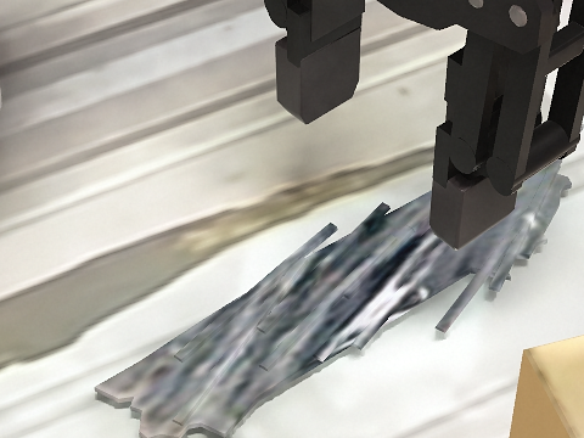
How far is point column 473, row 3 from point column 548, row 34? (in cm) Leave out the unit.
1.5
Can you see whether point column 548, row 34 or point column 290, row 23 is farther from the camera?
point column 290, row 23
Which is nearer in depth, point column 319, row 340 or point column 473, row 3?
point column 473, row 3
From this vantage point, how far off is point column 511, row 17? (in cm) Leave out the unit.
30.2
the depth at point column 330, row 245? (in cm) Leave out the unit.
41.0
